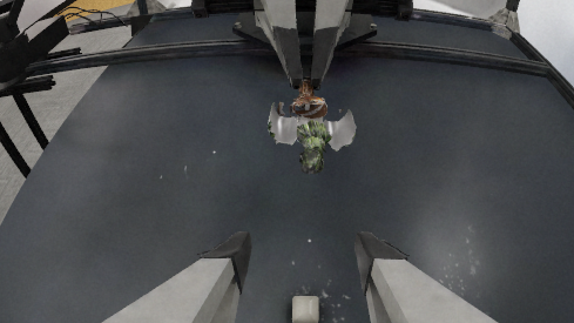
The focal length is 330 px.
(1) Left of the end effector or right of it, where's pixel 133,296? Tell me briefly.
Solution: To grasp pixel 133,296, the jaws have to slide left.
(2) side-to-side offset of pixel 85,107 from fingertips
Answer in a sentence.
Solution: Centering the tool tip on pixel 85,107 calls for a sideways translation of 30.1 cm to the left.
(3) Project the fingertip-to-pixel 348,101 vector onto the approach axis: how long is it? Answer in a sentence.
Solution: In the pointing direction, the distance still to close between the jaws and pixel 348,101 is 25.3 cm.
(4) State the up/down offset of pixel 133,296 from the gripper's pointing line in the gripper frame. Answer in a sentence.
Solution: The TCP, moving up or down in the tool frame to center on pixel 133,296, needs to go 8.5 cm down.
(5) Operator check: pixel 348,101 left or right of TCP? Answer in a sentence.
Solution: Relative to the end effector, pixel 348,101 falls on the right.
(6) would 19 cm of forward travel leave the gripper short of pixel 85,107
Write 1 for yes and 0 for no.
Solution: 1
(7) Robot, how far forward along the gripper's pointing direction is pixel 133,296 from your fingertips? Answer in a sentence.
Solution: The gripper's remaining advance to be level with pixel 133,296 is 2.2 cm.
